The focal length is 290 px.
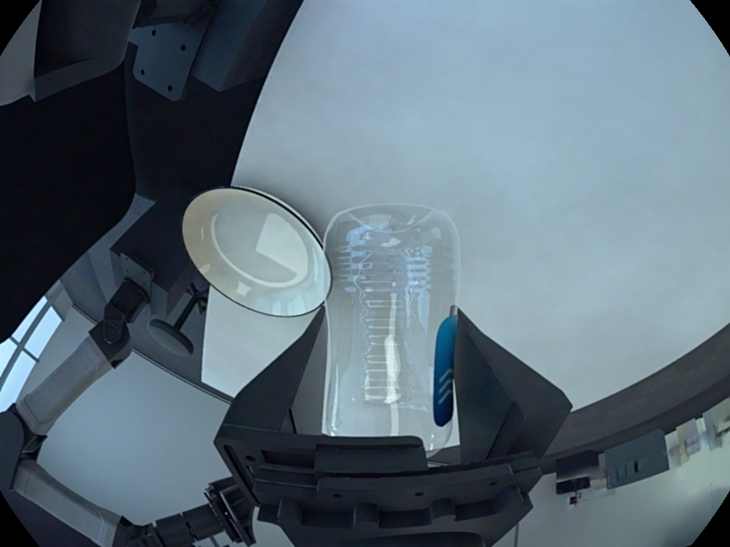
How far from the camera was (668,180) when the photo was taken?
159mm

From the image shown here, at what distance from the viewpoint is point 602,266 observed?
0.246 metres

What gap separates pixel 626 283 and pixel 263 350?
1.910 feet

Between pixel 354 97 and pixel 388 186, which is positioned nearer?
pixel 354 97

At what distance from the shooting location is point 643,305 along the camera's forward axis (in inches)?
10.50

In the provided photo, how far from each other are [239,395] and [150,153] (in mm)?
651

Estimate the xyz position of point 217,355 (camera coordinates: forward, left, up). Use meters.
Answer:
(0.600, 0.342, -0.190)

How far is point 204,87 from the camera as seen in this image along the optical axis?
37.2 centimetres

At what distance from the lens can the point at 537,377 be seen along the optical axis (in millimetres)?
88

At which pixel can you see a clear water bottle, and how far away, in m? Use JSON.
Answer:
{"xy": [394, 259], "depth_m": 0.105}

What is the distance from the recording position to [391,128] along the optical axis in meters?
0.205

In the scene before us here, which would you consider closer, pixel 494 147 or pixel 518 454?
pixel 518 454

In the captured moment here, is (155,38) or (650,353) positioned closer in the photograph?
(155,38)

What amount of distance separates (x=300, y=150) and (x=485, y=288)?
0.235 metres

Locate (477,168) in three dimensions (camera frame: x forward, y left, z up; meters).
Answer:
(0.213, -0.091, 0.084)

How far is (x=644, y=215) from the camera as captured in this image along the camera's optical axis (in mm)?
192

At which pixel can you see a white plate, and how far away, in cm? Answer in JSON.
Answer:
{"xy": [248, 270], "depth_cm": 34.1}

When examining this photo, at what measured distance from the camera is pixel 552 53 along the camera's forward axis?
13.4cm
